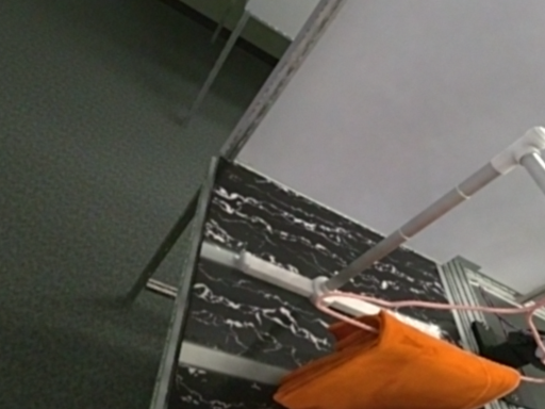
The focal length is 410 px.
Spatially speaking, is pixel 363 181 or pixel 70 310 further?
pixel 70 310

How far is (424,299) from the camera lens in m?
1.055

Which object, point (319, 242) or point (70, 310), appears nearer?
point (319, 242)

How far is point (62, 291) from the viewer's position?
1.320m

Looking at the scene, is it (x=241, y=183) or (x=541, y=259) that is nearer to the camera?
(x=241, y=183)

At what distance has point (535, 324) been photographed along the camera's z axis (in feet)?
4.309

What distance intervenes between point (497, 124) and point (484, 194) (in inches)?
8.19

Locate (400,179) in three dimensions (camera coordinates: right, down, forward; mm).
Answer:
(314, -65, 1027)

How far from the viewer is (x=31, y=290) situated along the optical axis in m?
1.268

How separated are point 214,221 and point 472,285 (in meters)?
0.847

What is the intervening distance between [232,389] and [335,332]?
17.7cm

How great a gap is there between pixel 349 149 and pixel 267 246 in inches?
12.29

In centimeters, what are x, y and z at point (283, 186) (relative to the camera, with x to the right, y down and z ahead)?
(2.4, -4.8, 103.4)

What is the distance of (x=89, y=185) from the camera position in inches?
64.39

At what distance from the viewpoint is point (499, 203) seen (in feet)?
3.512

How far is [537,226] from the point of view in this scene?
1120 mm

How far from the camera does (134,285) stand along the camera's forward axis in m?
1.365
